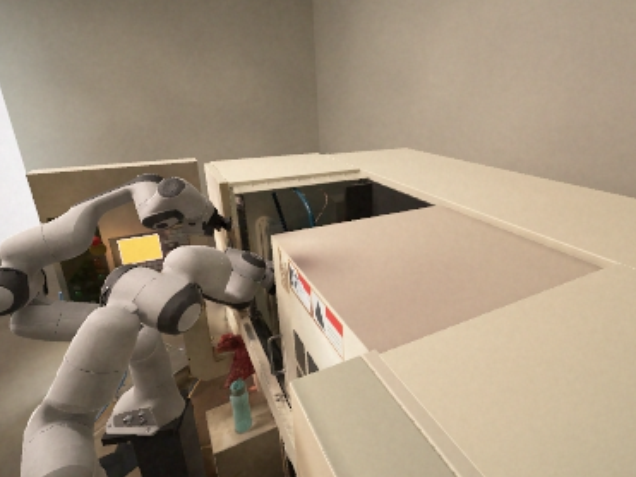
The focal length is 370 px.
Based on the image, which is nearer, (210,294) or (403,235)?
(403,235)

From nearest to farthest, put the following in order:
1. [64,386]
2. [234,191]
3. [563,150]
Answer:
1. [64,386]
2. [234,191]
3. [563,150]

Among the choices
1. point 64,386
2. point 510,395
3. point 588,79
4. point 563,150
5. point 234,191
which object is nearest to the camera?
point 510,395

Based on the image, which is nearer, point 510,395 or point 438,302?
point 510,395

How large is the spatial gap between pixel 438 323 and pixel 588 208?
2.588ft

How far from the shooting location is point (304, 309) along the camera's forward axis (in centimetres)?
83.9

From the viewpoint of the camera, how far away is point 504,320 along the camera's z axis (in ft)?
1.782

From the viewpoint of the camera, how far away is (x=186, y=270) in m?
0.936

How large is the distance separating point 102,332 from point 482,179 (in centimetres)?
130.5

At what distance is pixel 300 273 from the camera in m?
0.814

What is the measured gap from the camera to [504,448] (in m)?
0.353

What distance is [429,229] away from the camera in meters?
0.991

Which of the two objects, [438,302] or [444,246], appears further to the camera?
[444,246]

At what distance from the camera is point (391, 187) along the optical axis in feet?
4.827

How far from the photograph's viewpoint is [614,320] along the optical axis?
514mm

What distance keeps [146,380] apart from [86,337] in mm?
531

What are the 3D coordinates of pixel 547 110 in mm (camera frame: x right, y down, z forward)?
(1459, -803, 2099)

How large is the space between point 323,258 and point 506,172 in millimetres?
1105

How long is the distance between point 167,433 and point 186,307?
671 millimetres

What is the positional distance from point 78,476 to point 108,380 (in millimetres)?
162

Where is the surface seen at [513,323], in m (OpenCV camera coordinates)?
(0.303, 0.130, 0.533)

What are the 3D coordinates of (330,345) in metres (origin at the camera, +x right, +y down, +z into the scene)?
(0.033, 0.199, 0.714)

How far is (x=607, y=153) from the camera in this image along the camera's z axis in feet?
5.931
